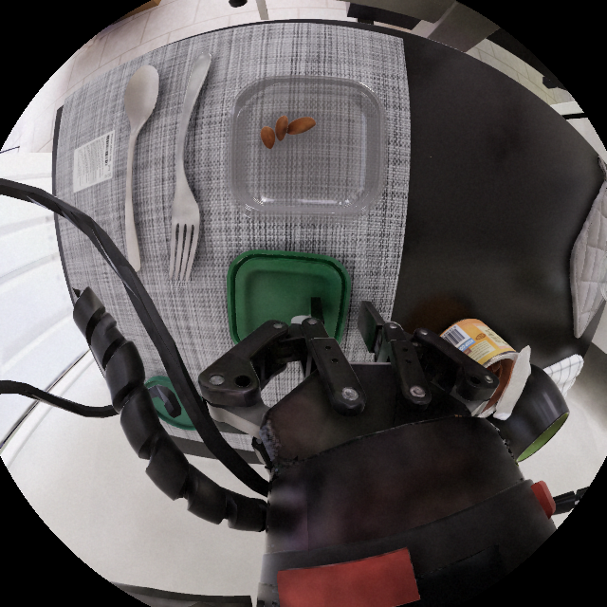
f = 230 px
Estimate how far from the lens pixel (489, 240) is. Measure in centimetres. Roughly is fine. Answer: 15 cm
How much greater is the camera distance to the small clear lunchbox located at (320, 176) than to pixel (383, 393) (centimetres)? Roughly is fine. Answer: 6 cm
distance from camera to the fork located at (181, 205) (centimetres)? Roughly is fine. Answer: 14 cm
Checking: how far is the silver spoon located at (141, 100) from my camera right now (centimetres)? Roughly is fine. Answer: 10 cm
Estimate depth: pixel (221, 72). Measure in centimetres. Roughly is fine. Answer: 10 cm
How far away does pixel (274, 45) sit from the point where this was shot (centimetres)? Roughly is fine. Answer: 9 cm
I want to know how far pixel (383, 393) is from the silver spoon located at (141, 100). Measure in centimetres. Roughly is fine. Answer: 25 cm
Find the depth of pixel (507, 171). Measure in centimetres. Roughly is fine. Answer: 13 cm
